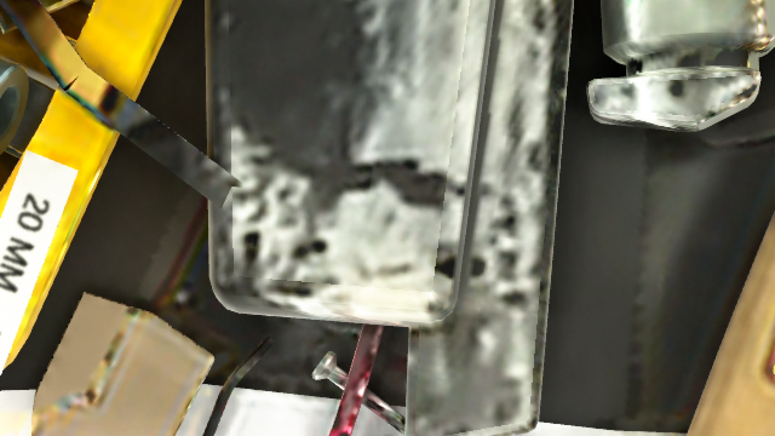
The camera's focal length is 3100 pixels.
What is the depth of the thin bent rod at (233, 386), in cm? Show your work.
Actual size ≈ 2.4 cm
Opposite edges: (203, 432), (267, 336)
Size in pixels = √((267 − 203)² + (432 − 336)²) = 115 px
Distance from the camera = focal length × actual size / size in pixels = 3100 × 2.4 / 115 = 64.7 cm
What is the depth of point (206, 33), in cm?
61.0
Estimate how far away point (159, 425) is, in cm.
63.6
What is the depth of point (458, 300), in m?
0.61
